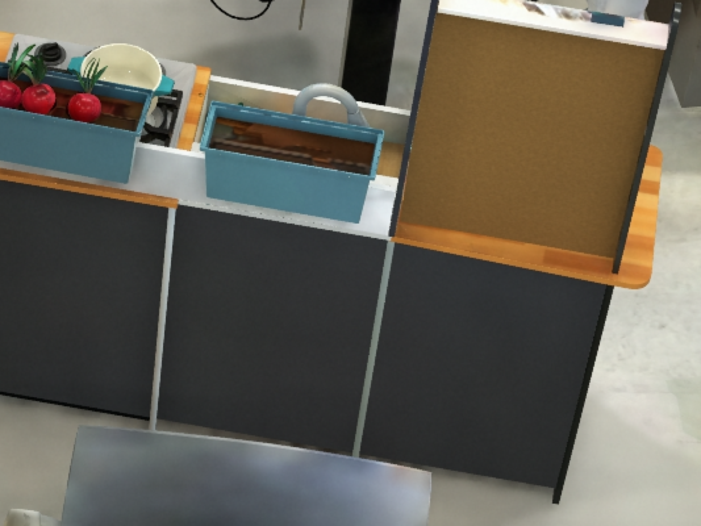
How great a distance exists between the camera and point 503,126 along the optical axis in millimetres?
4449

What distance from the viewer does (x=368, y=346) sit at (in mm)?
4803

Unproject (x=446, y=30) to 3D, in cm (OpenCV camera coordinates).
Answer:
(13.6, -32.9, 432.5)

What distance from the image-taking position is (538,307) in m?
4.680

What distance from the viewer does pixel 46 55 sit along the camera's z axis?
475.2 centimetres

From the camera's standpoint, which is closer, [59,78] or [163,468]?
[163,468]

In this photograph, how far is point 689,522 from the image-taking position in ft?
16.518

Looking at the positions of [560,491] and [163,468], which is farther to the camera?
[560,491]

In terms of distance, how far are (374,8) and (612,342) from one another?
71.7 centimetres

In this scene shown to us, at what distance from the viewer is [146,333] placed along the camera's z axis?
4.854 metres

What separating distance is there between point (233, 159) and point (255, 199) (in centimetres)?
9.1

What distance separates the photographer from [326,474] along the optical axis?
13.338ft

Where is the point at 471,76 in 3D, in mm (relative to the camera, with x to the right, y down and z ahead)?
(174, -267, 4383)

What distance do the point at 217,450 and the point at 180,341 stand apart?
811mm

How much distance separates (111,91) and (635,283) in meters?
0.837

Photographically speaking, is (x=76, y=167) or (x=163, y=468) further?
(x=76, y=167)

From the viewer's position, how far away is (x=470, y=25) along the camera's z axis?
14.144ft
